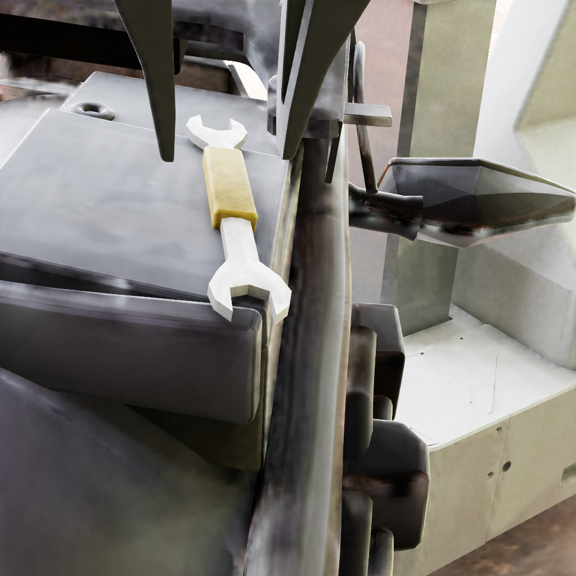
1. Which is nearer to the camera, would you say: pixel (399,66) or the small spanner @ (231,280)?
The small spanner @ (231,280).
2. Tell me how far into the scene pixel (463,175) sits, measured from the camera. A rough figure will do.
0.51 metres.
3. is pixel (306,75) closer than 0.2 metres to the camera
No.
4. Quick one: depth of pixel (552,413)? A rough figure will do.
1.17 metres.
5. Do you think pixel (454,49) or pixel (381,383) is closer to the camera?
Pixel (381,383).
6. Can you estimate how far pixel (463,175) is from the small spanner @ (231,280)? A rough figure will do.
0.29 metres.
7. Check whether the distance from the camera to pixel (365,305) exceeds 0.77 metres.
No.
